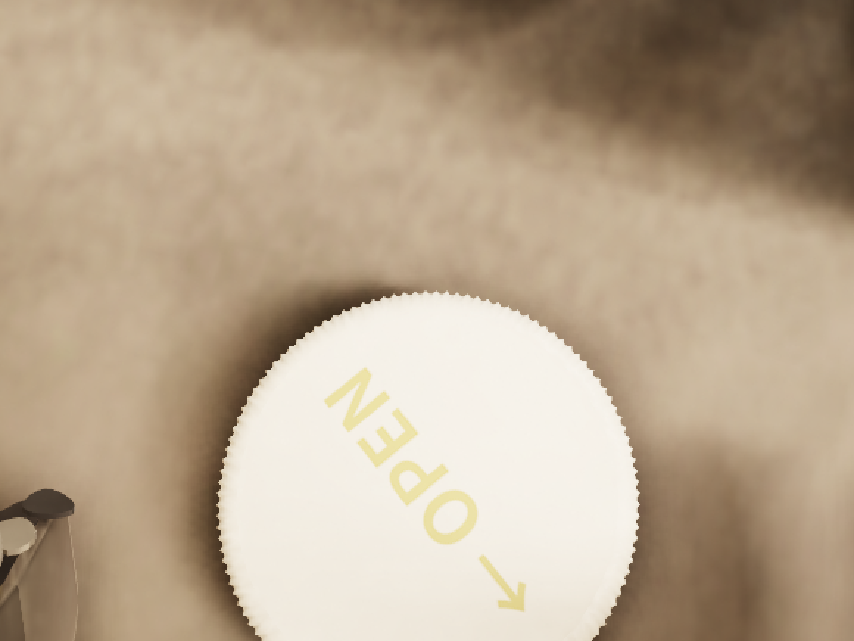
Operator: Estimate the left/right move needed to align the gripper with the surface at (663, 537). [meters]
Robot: 0.014 meters right.
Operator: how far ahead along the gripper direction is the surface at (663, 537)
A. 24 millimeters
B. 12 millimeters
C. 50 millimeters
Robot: B.
